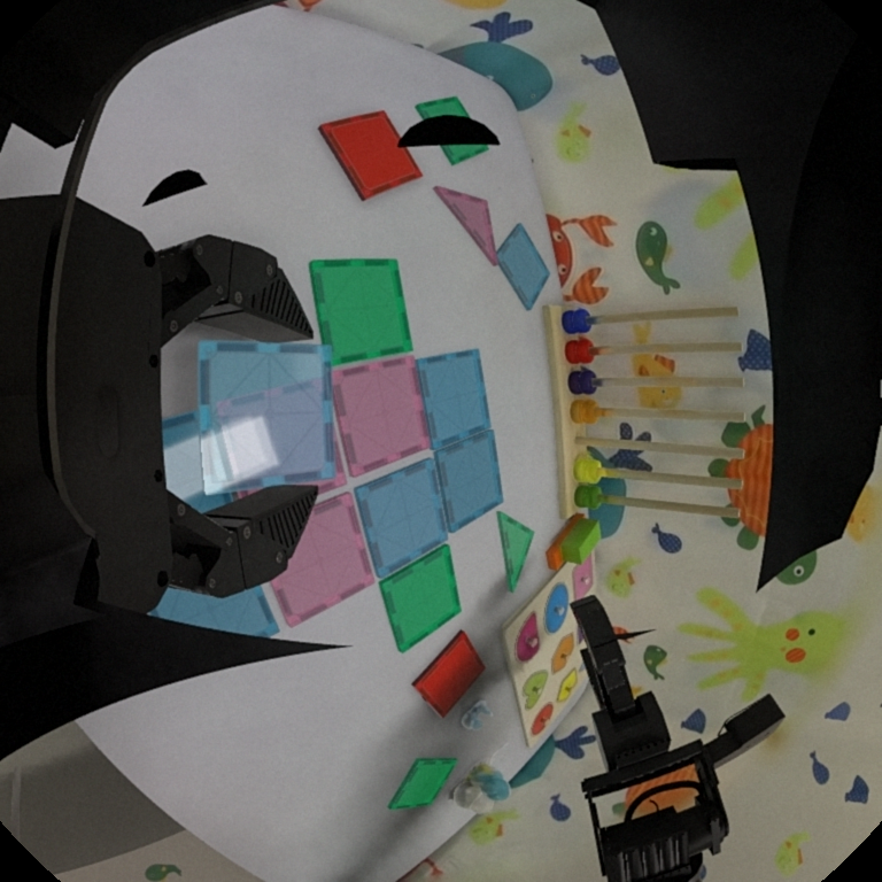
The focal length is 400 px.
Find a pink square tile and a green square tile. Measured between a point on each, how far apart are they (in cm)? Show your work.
Pink square tile: at (387, 402), depth ≈ 29.1 cm
Green square tile: at (357, 311), depth ≈ 26.9 cm
Offset in the image plane ≈ 6.6 cm
Depth offset = 29.1 − 26.9 = 2.2 cm
Distance = √(offset in the image plane² + depth offset²) = √(6.6² + 2.2²) = 7.0 cm
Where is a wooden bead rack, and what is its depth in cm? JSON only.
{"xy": [563, 397], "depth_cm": 45.8}
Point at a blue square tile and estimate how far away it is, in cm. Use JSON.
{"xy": [270, 385], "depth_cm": 19.1}
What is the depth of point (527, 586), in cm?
44.5
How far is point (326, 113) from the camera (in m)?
0.236
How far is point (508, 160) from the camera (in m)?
0.395
